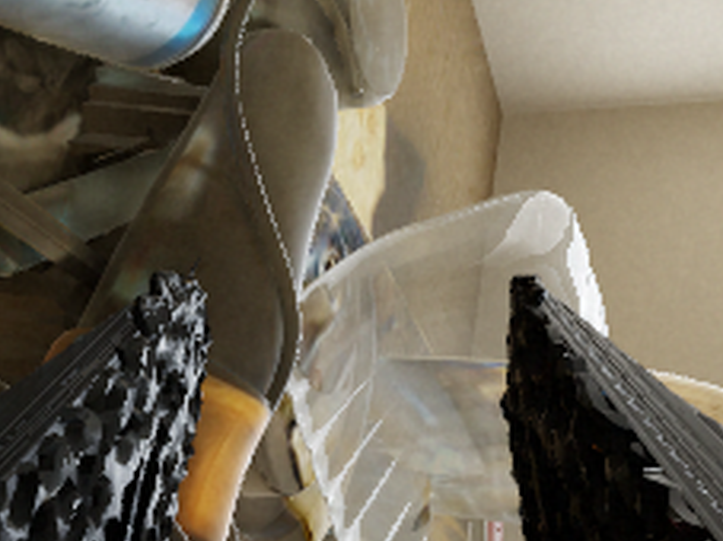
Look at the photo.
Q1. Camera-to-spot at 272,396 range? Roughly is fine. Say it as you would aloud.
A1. Ten inches.

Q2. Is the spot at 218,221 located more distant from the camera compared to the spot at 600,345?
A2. Yes.

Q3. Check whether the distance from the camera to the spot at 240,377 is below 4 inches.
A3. No.

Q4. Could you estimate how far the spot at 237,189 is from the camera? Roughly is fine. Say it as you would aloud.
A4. Ten inches.

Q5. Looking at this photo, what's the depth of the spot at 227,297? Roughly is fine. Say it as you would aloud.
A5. Nine inches.

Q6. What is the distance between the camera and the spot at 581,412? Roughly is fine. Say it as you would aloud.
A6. Three inches.

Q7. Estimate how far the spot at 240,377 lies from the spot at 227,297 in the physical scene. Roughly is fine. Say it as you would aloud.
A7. One inch.

